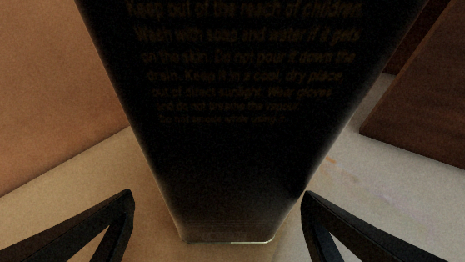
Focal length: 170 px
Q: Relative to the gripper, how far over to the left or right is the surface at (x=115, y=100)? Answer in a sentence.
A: It's 14.0 cm to the left.
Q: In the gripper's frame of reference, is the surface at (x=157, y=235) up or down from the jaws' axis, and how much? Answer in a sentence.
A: The TCP, moving up or down in the gripper's own frame to center on the surface at (x=157, y=235), needs to go 6.6 cm down.
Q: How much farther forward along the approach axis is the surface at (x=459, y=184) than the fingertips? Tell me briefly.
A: Approximately 7.7 cm.
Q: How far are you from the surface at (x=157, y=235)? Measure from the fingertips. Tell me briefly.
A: Looks like 8.6 cm.
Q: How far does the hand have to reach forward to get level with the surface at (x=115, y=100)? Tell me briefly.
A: Roughly 16.4 cm ahead of the tips.
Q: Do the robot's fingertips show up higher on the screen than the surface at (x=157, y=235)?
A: Yes.
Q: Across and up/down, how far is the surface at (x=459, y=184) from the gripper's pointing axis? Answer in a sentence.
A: Move the gripper 27.1 cm to the right and 5.7 cm down.
